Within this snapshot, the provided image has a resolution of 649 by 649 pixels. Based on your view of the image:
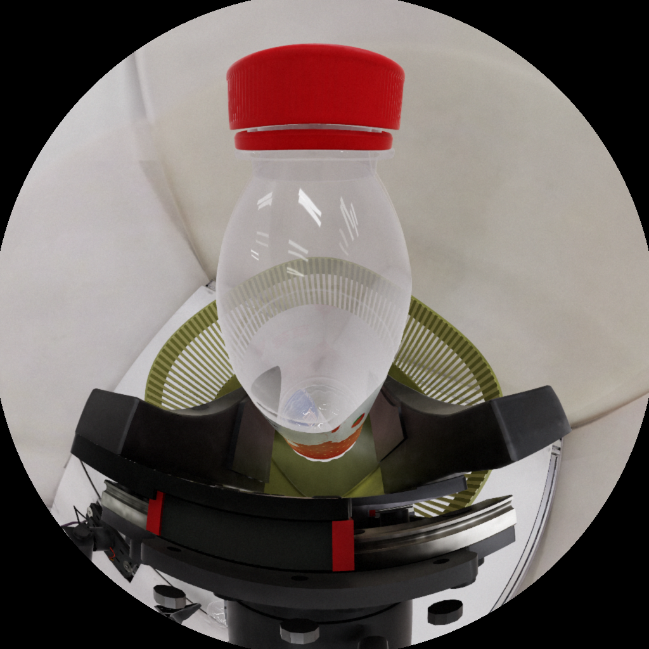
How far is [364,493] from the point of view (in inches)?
10.44

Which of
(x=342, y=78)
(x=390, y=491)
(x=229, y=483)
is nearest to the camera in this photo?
(x=342, y=78)

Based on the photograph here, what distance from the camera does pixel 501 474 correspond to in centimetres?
30.2

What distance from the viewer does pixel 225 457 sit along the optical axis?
6.5 cm

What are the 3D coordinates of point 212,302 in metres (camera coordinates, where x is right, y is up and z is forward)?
(-0.103, 0.020, 0.193)

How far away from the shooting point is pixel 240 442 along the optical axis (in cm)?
7.4

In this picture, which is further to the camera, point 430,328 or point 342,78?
point 430,328

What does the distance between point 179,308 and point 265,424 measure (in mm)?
649

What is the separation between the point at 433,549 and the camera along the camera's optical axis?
20 millimetres

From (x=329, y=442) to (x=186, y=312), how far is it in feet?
2.119

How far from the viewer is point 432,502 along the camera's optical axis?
122 millimetres

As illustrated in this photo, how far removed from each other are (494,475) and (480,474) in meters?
0.379

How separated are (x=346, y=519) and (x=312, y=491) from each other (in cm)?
41.0

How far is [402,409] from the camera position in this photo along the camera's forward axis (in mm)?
75

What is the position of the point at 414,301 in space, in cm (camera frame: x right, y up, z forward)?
(7.7, 2.0, 18.5)

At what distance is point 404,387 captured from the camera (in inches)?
3.73

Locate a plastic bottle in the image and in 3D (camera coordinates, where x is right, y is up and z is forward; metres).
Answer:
(341, 258), at (0.003, 0.011, 0.036)

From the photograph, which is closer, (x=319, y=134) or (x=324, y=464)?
(x=319, y=134)
